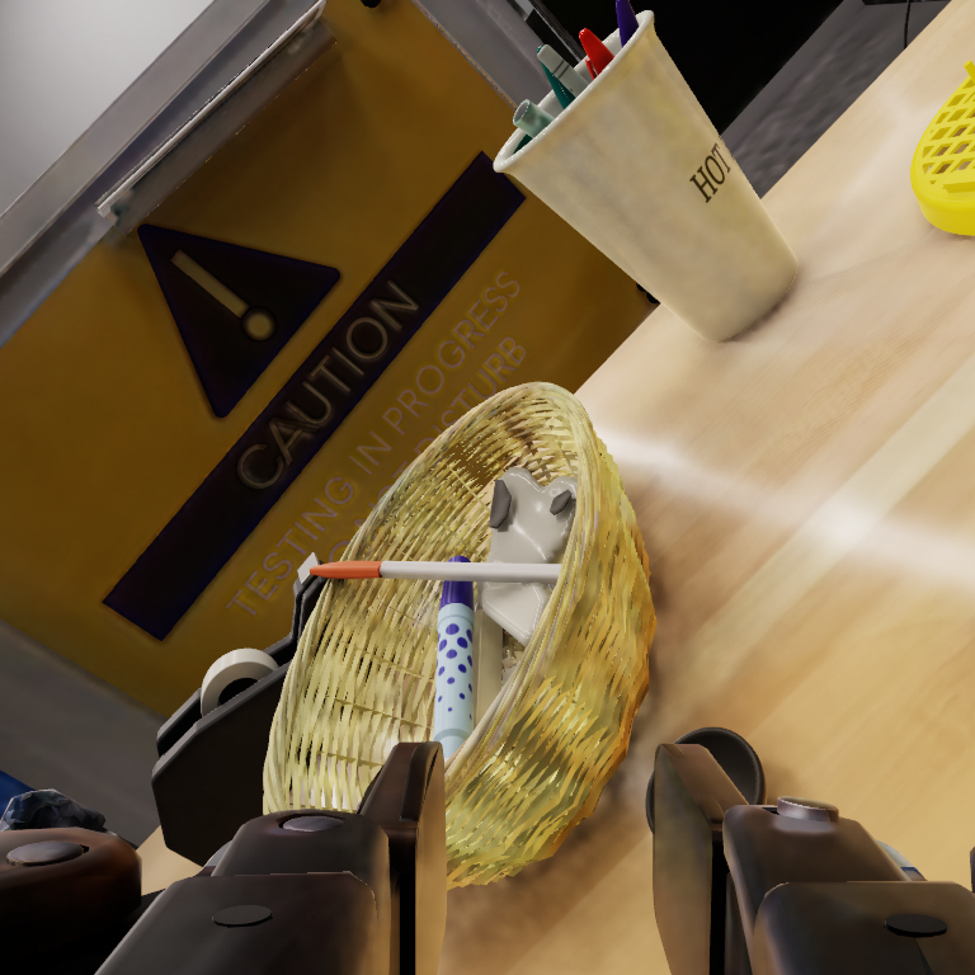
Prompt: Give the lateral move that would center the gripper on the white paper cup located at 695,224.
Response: 65 millimeters to the right

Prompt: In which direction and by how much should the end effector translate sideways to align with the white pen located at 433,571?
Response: 48 millimeters to the left

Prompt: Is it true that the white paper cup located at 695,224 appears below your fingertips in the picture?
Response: no

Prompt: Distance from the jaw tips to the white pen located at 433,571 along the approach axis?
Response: 265 millimeters

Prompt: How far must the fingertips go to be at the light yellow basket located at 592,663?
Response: 152 millimeters

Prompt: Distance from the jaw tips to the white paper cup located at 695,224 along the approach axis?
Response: 270 millimeters

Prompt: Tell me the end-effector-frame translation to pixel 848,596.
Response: 89 millimeters to the right, 22 millimeters up, 151 millimeters forward

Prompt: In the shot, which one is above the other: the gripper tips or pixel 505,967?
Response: the gripper tips

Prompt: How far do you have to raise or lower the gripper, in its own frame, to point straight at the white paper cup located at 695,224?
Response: 177 millimeters up

